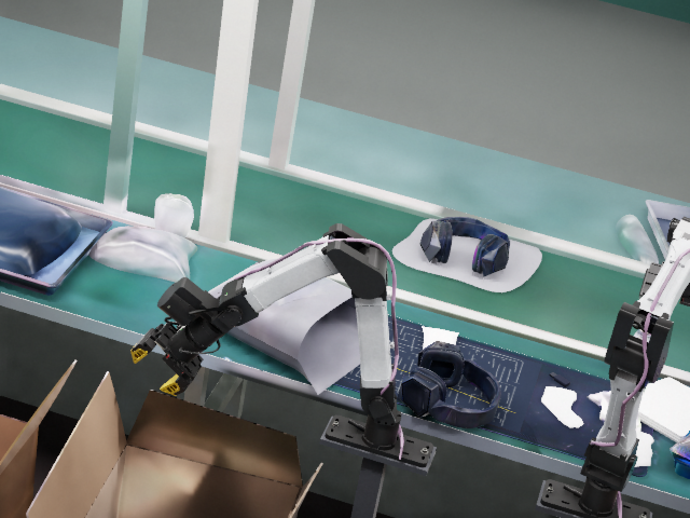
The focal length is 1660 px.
[INFO] depth of the white plastic bag at x=129, y=255 (meters): 3.5
[INFO] range to the dark blue headphones at x=435, y=373 (meters): 3.2
[INFO] Euclidean distance the translucent bag at x=642, y=251 to the white cloth at x=555, y=399 (meters): 0.7
[INFO] true distance the spot at x=506, y=263 to the white plastic bag at x=129, y=255 (meters): 0.9
[INFO] sensor-to-spot at x=126, y=146 distance (meters): 3.6
[INFO] depth reading for the translucent bag at x=642, y=251 (meters): 3.9
